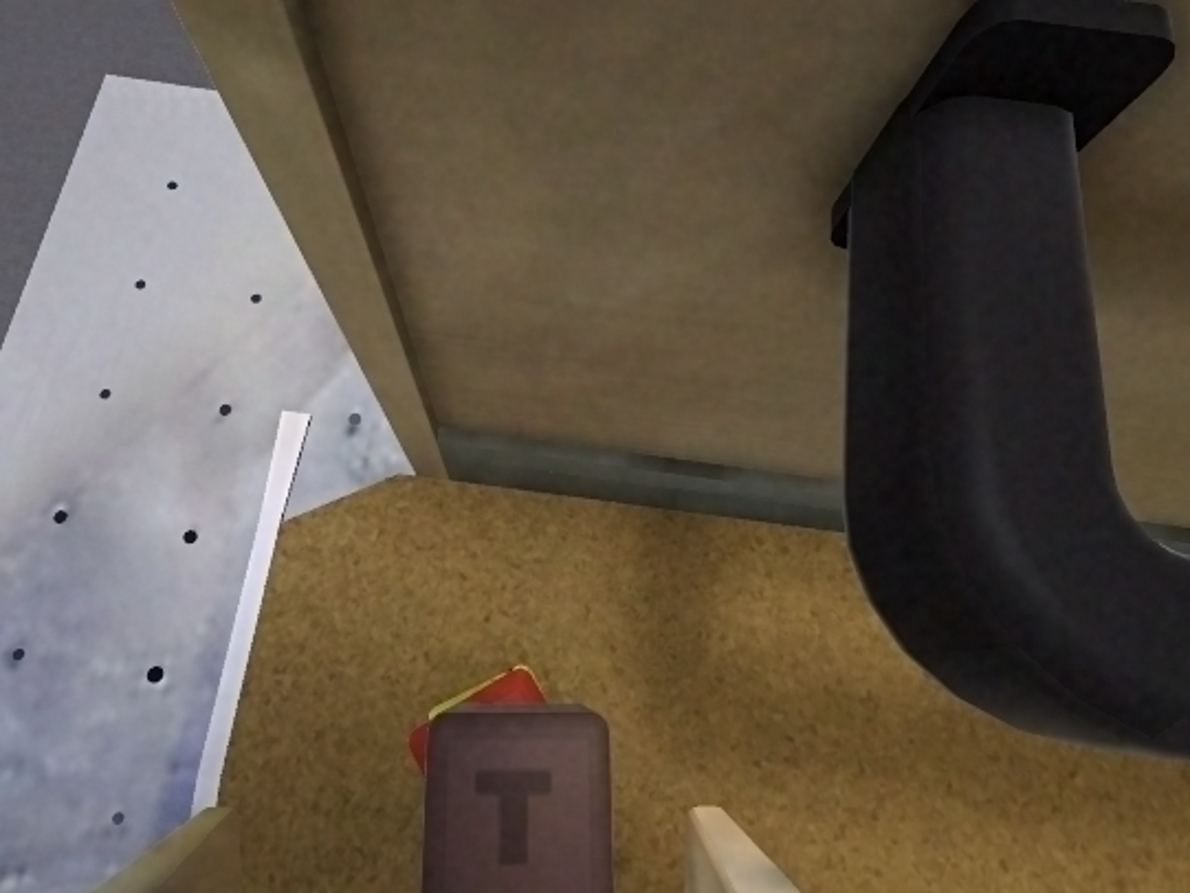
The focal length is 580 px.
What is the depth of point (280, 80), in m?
0.086
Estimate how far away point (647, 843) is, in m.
0.196
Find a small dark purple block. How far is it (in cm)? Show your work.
Pixel: (480, 795)
Endpoints: (424, 810), (611, 810)
Size in the image = 611 - 424 = 187 px
True size ≈ 3.3 cm
Depth = focal length × true size / size in the image = 580 × 3.3 / 187 = 10.2 cm
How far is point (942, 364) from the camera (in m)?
0.068
